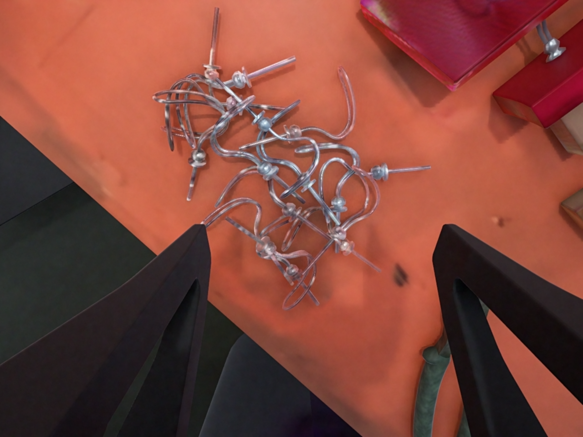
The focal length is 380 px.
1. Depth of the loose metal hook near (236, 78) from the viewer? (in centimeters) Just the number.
16.7
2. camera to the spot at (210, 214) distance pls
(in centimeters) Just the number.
19.5
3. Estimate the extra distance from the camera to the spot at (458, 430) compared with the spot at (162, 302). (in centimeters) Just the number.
20.4
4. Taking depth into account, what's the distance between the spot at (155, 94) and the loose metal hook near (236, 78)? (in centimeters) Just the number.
3.5
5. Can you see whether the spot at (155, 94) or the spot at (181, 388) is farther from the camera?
spot at (155, 94)
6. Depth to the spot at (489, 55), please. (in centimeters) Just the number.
14.5
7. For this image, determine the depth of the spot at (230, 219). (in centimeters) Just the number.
18.2
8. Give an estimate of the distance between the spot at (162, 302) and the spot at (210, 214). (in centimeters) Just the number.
12.5
